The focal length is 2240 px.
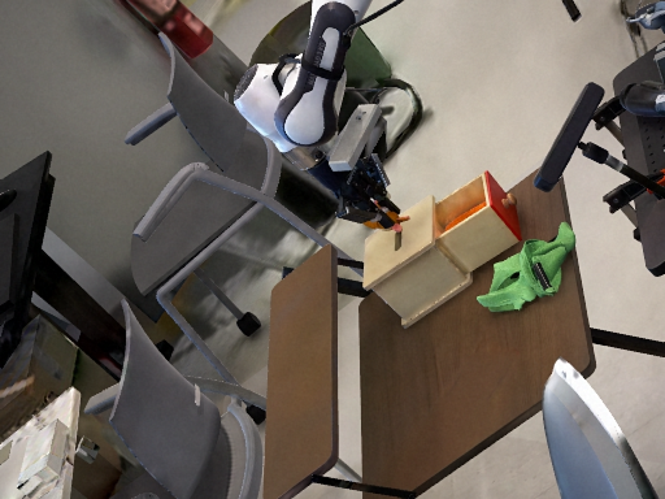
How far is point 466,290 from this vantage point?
12.222 ft

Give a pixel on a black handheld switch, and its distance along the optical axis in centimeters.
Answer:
(652, 99), 348.5 centimeters

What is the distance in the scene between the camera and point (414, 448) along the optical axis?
137.54 inches

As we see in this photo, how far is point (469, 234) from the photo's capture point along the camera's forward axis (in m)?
3.699

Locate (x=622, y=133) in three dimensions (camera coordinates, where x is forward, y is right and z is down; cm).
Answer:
(361.9, 47.0, -18.8)

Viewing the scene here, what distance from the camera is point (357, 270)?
17.965 feet

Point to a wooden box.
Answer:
(420, 263)

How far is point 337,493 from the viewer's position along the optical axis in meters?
5.117

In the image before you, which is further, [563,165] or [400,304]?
[400,304]

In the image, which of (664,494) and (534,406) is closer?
(534,406)

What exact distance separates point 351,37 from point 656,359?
1.393 meters

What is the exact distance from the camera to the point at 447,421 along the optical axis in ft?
11.414

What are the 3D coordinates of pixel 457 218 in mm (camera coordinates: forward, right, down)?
(3789, 212, -52)

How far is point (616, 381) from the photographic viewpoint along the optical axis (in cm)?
459.0

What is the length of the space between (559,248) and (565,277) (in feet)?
0.172

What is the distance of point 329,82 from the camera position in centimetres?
345.0

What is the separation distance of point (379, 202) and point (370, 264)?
0.114 meters

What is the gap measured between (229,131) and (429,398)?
1.986 metres

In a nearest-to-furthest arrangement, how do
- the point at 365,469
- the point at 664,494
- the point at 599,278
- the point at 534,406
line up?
1. the point at 534,406
2. the point at 365,469
3. the point at 664,494
4. the point at 599,278

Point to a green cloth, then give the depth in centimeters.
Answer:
(546, 259), 354.1 centimeters
